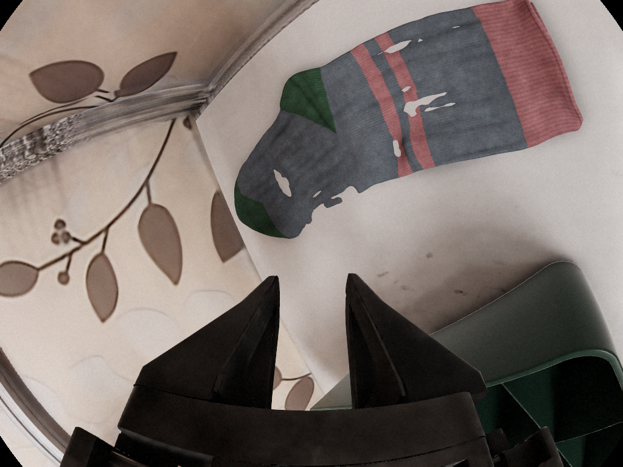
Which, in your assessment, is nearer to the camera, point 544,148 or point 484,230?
point 544,148

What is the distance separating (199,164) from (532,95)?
38.1 cm

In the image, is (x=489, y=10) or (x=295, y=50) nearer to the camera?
(x=489, y=10)

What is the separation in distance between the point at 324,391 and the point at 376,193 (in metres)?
0.392

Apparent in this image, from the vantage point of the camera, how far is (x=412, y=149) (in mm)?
143

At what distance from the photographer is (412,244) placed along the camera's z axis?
179 millimetres

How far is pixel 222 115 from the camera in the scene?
0.829 feet

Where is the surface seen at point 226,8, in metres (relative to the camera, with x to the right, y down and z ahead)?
(-0.085, -0.226, 0.177)

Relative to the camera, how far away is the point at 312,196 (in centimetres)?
22.1

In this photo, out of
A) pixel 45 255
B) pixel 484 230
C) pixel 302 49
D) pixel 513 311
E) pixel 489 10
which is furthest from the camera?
pixel 45 255

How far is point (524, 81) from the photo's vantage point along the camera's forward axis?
0.083m

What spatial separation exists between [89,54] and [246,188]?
22.3 centimetres

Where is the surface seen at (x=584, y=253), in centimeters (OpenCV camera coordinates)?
(16.9, 1.2, 9.3)

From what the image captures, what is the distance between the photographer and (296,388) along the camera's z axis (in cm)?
42.1

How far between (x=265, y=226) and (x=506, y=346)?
225mm

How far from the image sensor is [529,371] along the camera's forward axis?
67 millimetres

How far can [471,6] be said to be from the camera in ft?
0.265
